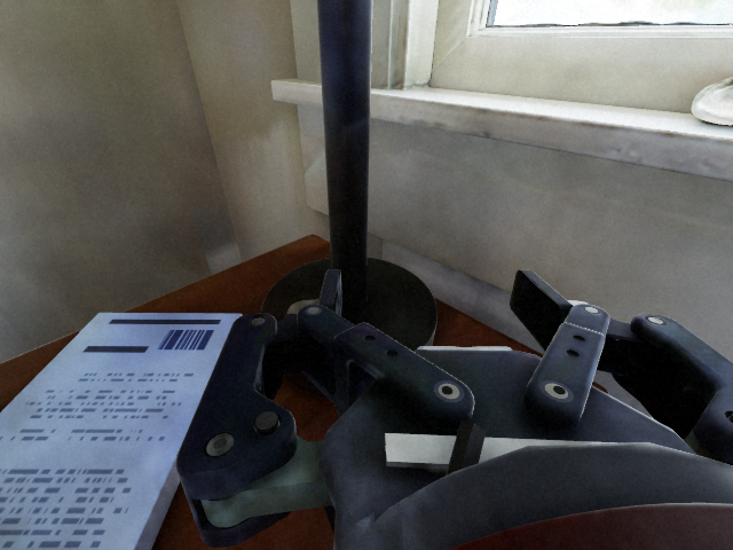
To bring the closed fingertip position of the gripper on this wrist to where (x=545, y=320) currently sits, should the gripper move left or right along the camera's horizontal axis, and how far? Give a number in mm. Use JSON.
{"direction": "right", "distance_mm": 43}

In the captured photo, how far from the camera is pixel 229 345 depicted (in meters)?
0.097

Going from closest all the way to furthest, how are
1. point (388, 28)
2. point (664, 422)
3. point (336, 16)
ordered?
point (664, 422) < point (336, 16) < point (388, 28)

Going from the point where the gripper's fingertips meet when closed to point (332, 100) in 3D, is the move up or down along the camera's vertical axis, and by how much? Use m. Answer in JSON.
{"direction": "up", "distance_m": 0.099}

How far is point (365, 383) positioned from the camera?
0.104m

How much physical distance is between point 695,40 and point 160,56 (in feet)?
2.218

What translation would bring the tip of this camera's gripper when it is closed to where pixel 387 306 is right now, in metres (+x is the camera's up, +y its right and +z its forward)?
(-0.026, -0.012, 0.103)

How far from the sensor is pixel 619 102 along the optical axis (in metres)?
0.255

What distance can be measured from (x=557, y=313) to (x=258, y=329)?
11.1 cm

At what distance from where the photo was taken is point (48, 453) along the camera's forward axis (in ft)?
0.628

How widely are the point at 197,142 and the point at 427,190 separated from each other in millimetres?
518

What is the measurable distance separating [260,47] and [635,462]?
0.547 metres

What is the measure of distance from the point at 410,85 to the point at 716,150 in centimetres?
24.0

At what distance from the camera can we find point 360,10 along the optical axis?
0.160 metres

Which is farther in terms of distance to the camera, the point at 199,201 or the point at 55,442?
the point at 199,201

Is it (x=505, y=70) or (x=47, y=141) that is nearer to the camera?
(x=505, y=70)

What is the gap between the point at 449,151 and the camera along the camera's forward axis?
30.2cm

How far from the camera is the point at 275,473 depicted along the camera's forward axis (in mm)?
70

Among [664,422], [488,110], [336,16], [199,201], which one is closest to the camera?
[664,422]

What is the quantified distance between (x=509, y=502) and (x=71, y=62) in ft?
2.279

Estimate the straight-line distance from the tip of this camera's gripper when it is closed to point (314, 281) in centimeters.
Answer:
15.3

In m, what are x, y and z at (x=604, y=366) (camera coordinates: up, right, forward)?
(-0.033, 0.086, 0.117)

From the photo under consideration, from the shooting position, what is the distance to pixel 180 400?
221 mm

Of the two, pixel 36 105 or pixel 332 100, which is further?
pixel 36 105

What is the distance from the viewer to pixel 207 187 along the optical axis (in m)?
0.678

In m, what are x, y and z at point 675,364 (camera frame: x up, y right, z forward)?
(-0.030, 0.102, 0.107)

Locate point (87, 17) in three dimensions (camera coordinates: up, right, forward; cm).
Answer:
(36.3, -39.4, 45.8)
